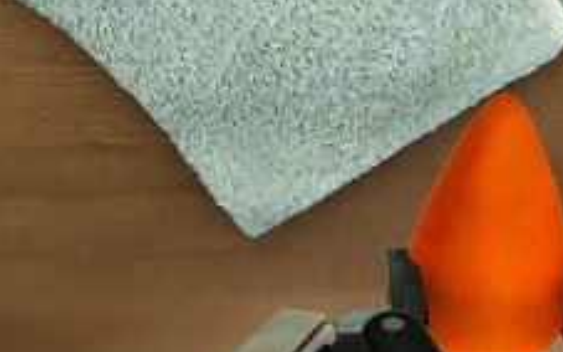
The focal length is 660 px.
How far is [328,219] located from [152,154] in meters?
0.082

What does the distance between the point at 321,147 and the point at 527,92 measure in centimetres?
8.9

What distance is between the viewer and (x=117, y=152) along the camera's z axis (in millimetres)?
302

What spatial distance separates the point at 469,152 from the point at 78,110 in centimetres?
20.3

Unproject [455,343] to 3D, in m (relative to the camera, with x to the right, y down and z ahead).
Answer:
(0.040, 0.039, 0.147)

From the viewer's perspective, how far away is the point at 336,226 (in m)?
0.304

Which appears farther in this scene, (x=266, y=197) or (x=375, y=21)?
(x=266, y=197)

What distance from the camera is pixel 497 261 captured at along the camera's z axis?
13.6 centimetres

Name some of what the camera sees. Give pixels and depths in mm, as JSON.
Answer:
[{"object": "orange toy carrot", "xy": [504, 206], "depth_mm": 134}]

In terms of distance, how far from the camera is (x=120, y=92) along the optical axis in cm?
29.0

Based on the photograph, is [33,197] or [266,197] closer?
[266,197]

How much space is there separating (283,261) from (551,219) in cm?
19.0

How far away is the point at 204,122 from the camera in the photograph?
0.895ft

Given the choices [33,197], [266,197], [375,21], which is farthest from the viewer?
[33,197]

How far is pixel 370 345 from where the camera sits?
0.115 meters

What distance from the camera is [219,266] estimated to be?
321mm

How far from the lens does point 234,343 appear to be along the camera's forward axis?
34.0 centimetres

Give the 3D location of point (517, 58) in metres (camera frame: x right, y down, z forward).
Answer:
(0.090, -0.045, 0.243)
